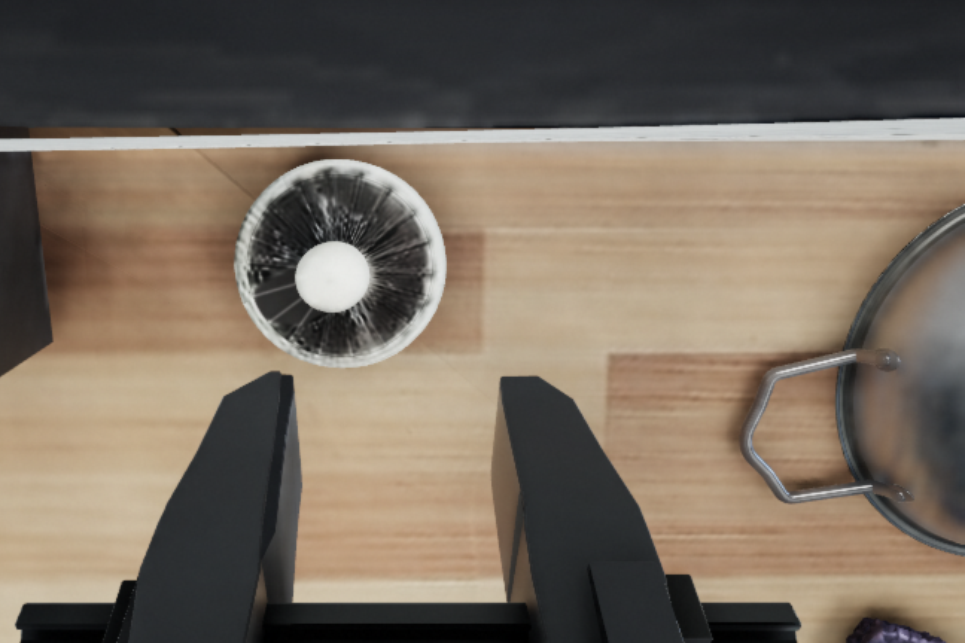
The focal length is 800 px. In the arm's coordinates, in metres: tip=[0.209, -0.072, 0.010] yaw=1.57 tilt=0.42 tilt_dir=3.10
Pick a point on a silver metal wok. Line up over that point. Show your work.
Silver metal wok: pixel (892, 349)
Going straight down, the gripper lands at: (395, 354)
Gap right in the picture ≈ 0.115 m
Gap up in the picture ≈ 0.003 m
Picture right, in the arm's axes = (cos(yaw), sin(yaw)) = (cos(1.57), sin(1.57)) = (0.001, 1.000)
Picture up, in the arm's axes = (-sin(yaw), cos(yaw)) = (-1.000, 0.001)
Move = gap right · picture right + gap up · picture up = 0.115 · (0.001, 1.000) + 0.003 · (-1.000, 0.001) = (-0.003, 0.115) m
New position = tip + move = (0.209, -0.072) + (-0.003, 0.115) = (0.206, 0.043) m
Distance to move = √((-0.003)² + 0.115²) = 0.115 m
Already lined up (within 0.02 m)? 0.115 ≥ 0.02, so no
